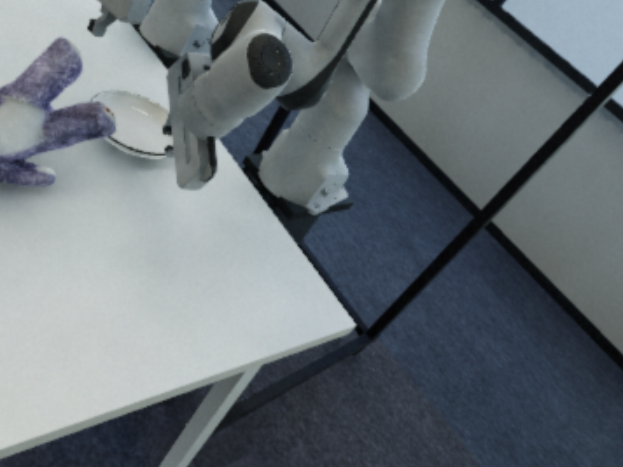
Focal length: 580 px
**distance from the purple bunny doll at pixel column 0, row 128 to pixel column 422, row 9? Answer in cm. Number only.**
65.6

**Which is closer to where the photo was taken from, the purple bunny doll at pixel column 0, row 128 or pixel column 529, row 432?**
purple bunny doll at pixel column 0, row 128

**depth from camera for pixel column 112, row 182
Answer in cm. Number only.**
96.3

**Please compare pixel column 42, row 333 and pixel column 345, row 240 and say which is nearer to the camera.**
pixel column 42, row 333

